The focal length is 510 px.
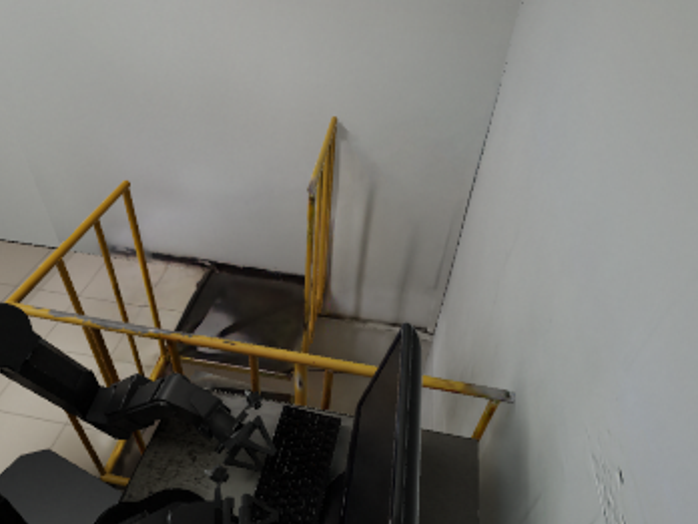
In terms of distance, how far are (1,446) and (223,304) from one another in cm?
110.1

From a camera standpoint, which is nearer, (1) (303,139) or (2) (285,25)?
(2) (285,25)

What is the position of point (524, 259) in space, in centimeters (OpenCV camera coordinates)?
(40.6, -0.1, 122.8)

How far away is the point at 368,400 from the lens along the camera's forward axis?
1.05 m

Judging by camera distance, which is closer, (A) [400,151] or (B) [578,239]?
(B) [578,239]

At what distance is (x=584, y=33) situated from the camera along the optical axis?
1.06 m

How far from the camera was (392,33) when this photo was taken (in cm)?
187.7

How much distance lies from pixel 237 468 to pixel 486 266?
0.99 m

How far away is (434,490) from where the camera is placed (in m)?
1.08

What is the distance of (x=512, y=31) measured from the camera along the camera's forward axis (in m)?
1.82

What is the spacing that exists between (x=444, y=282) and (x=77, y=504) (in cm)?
179.4

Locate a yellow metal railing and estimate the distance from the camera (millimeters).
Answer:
[171,336], 1186 millimeters

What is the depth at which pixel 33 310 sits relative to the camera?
4.003 feet

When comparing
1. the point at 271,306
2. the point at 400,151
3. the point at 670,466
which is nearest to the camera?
the point at 670,466

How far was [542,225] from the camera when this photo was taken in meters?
1.13

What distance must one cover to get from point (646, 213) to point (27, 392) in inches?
90.69

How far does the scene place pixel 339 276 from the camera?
2622mm

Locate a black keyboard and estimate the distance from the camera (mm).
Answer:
(287, 488), 1016 mm

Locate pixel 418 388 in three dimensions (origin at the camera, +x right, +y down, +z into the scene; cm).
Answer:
(11.2, 21.2, 84.8)
